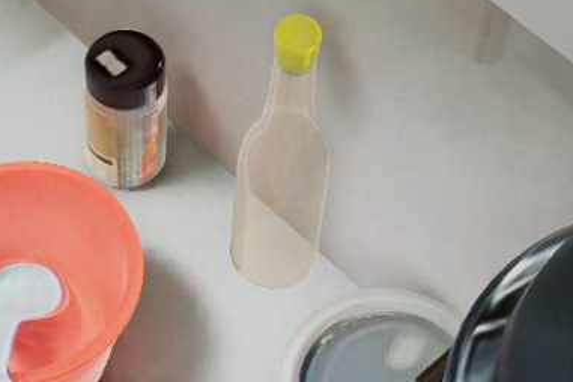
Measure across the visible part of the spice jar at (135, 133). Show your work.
Physical span ≈ 5.9 cm
Endpoints: (84, 133), (166, 133)
Apparent span = 166 − 84 = 82 px
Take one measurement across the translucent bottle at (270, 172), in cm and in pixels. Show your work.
Physical span ≈ 6.0 cm
Endpoints: (236, 169), (327, 179)
Apparent span = √((327 − 236)² + (179 − 169)²) = 92 px
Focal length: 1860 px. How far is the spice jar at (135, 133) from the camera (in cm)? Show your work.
Distance = focal length × physical span ÷ apparent span = 1860 × 5.9 ÷ 82 = 133.8 cm
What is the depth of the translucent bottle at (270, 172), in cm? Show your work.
Distance = focal length × physical span ÷ apparent span = 1860 × 6.0 ÷ 92 = 121.3 cm
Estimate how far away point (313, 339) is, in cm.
121.2
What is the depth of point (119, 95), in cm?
126.7
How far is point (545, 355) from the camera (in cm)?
70.3
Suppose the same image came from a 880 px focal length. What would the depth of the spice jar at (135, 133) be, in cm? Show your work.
Distance = focal length × physical span ÷ apparent span = 880 × 5.9 ÷ 82 = 63.3 cm
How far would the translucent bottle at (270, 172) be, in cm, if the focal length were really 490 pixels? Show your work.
Distance = focal length × physical span ÷ apparent span = 490 × 6.0 ÷ 92 = 32.0 cm
